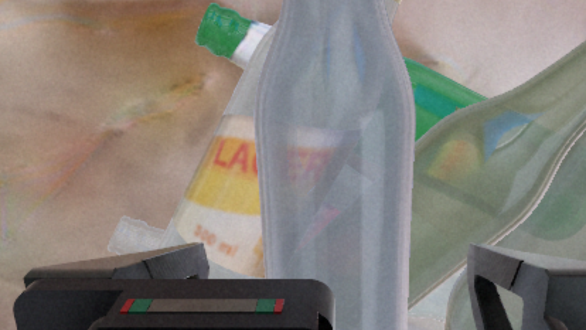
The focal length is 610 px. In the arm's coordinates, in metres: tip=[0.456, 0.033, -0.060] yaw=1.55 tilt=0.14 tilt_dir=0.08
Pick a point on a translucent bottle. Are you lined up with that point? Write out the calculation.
Translucent bottle: pixel (340, 47)
Spot straight below the gripper: (337, 212)
Error right in the image ~ 0.002 m
Error up in the image ~ 0.063 m
Image right, in the arm's axes = (cos(yaw), sin(yaw)) = (cos(1.55), sin(1.55)) = (0.021, 1.000)
Image up, in the arm's axes = (-sin(yaw), cos(yaw)) = (-1.000, 0.021)
Move = error right * image right + error up * image up = 0.002 * (0.021, 1.000) + 0.063 * (-1.000, 0.021) = (-0.063, 0.003) m
Target = tip + move = (0.456, 0.033) + (-0.063, 0.003) = (0.393, 0.036) m
Distance to move = sqrt((-0.063)**2 + 0.003**2) = 0.063 m
Lined up (within 0.02 m)? 0.063 >= 0.02, so no
